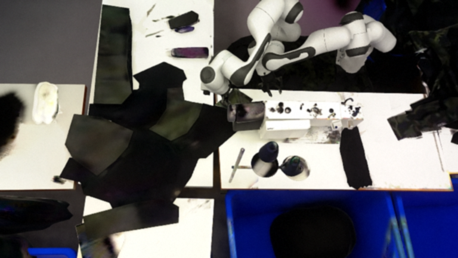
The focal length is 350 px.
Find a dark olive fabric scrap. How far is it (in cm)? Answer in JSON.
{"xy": [177, 117], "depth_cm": 207.9}
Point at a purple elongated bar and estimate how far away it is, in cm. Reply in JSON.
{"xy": [188, 51], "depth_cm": 220.1}
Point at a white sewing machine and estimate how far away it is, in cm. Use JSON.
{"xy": [312, 119], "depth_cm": 188.2}
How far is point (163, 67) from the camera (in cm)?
218.1
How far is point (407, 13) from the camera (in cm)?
246.7
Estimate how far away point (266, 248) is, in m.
2.616
